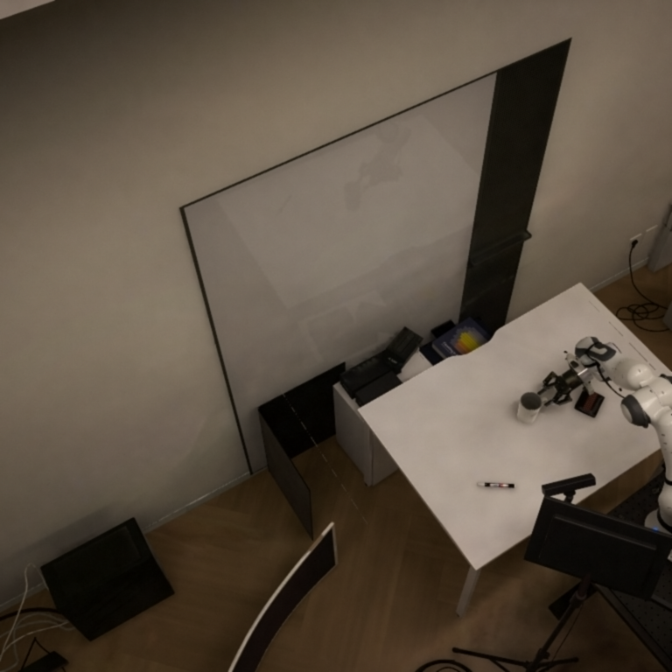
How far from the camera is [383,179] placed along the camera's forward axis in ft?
9.73

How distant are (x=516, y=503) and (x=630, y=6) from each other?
73.01 inches

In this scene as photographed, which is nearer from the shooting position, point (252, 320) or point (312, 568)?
point (252, 320)

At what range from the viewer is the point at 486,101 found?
2.95m

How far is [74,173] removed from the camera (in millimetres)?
2254

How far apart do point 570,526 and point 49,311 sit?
5.476 ft

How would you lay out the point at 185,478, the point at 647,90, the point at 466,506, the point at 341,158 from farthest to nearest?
the point at 185,478, the point at 647,90, the point at 466,506, the point at 341,158

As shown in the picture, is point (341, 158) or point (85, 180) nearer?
point (85, 180)

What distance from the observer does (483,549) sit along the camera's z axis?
3.13 metres

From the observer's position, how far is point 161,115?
89.18 inches

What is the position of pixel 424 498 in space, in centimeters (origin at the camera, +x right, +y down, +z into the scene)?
(34.1, 62.4, 325.1)

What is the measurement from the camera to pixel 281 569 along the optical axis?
3.85 meters

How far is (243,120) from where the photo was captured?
7.970 ft

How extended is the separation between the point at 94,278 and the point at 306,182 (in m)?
0.74

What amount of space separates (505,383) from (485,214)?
2.314 ft

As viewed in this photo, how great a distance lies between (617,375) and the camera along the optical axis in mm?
2902

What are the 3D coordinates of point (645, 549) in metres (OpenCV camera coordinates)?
(0.863, 0.595, 2.360)

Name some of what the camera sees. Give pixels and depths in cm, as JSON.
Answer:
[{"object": "black box", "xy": [138, 581], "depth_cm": 348.5}, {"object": "white cup", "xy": [528, 400], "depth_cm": 339.6}, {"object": "curved black panel", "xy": [325, 544], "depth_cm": 352.4}, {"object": "dark wallet", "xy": [590, 401], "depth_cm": 343.9}]
